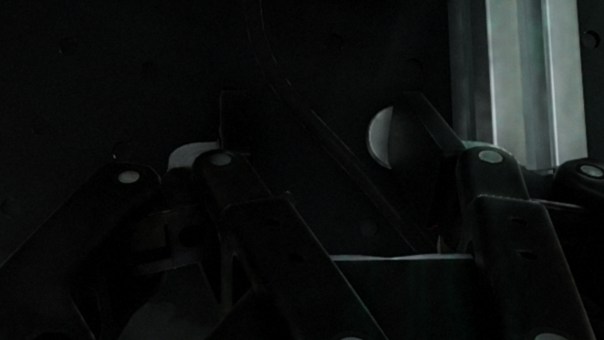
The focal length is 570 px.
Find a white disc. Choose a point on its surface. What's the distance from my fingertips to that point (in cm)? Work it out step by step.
Where the fingertips would meet: at (316, 118), depth ≈ 16.6 cm
White disc: at (379, 149), depth ≈ 16.8 cm
Forward = object depth - fingertip depth = 16.8 - 16.6 = 0.2 cm
Right of the fingertips ≈ 1.9 cm
Down from the fingertips ≈ 0.9 cm
Distance = √(forward² + right² + down²) = √(0.2² + 1.9² + 0.9²) = 2.1 cm
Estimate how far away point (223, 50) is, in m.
0.174
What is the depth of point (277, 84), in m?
0.166
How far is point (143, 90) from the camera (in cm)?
17.2
